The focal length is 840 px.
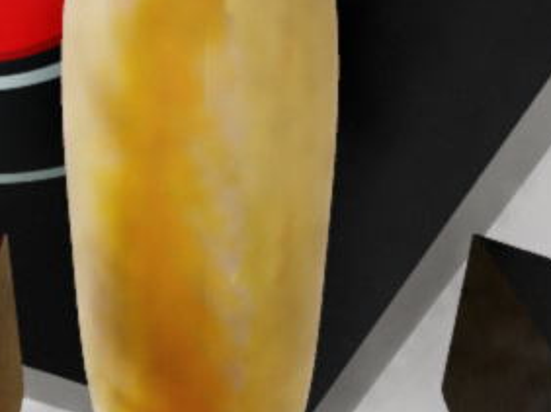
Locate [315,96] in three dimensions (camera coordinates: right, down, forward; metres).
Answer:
(0.005, -0.013, 0.099)

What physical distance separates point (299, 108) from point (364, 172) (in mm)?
42

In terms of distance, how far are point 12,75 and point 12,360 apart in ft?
0.144

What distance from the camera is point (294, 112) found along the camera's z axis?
97 mm

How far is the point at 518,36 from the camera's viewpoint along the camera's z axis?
0.418 ft

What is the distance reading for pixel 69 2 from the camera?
0.096m

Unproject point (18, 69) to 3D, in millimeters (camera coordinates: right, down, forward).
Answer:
(-38, -20, 120)

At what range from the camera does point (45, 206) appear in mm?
133

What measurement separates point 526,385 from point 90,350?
2.30 inches

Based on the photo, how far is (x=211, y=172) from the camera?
9.6cm

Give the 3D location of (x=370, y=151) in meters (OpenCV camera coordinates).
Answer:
(0.015, -0.009, 0.135)

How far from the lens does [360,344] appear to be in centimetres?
15.6

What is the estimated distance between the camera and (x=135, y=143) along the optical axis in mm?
95

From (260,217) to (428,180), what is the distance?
47mm

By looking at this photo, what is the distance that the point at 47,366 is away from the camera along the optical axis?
0.151m

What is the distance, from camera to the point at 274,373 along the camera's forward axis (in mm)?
116
